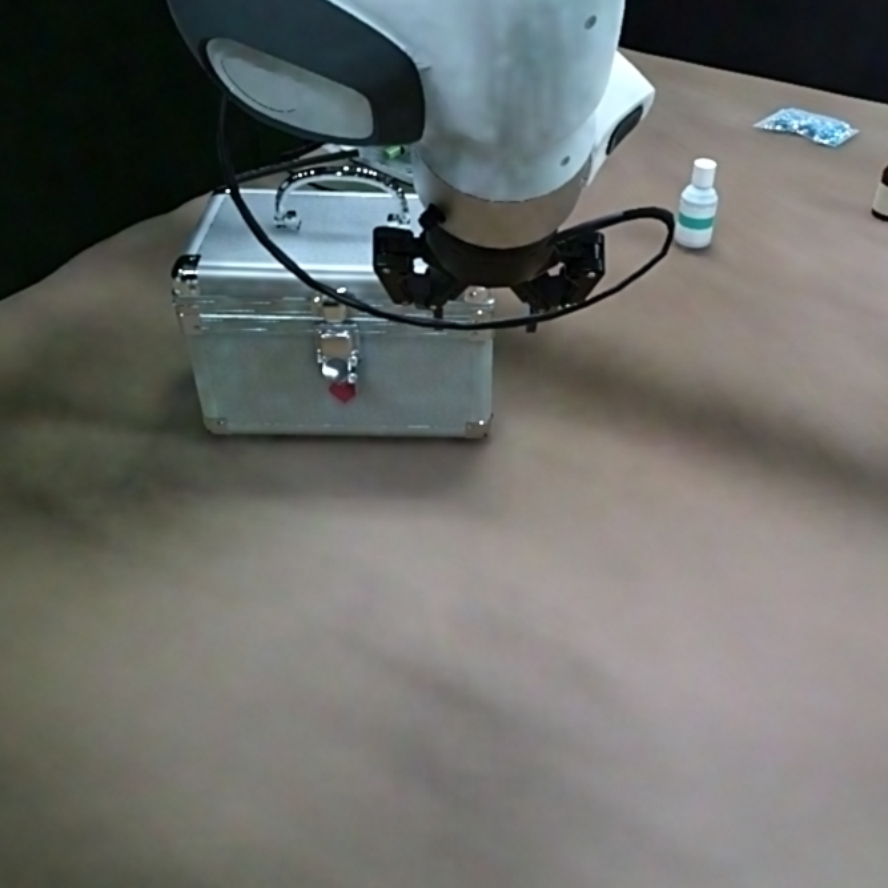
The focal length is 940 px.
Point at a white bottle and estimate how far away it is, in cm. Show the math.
Pixel: (692, 216)
Edge pixels: (691, 247), (701, 187)
Apparent size = sqrt((701 - 691)**2 + (247 - 187)**2) = 61 px
Physical size ~ 7.0 cm
Depth = focal length * physical size / apparent size = 940 * 7.0 / 61 = 107.9 cm
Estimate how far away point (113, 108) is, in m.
1.031
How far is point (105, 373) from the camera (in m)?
0.879
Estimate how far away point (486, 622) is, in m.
0.673
